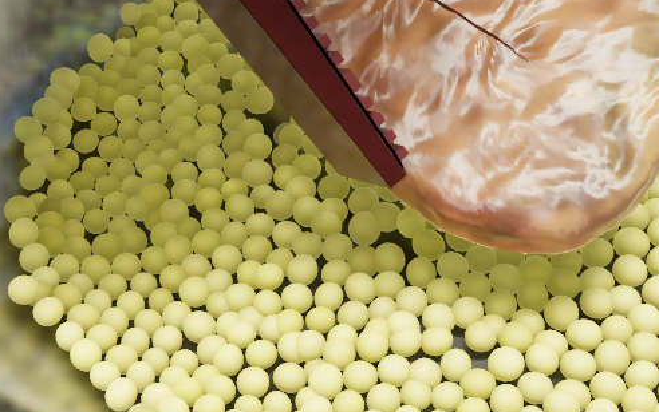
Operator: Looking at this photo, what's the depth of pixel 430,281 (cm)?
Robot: 23.2 cm
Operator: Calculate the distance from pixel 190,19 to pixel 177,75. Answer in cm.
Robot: 2.5 cm
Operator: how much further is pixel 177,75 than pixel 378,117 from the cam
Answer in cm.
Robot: 8.7 cm
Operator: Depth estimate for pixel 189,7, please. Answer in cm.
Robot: 29.7 cm
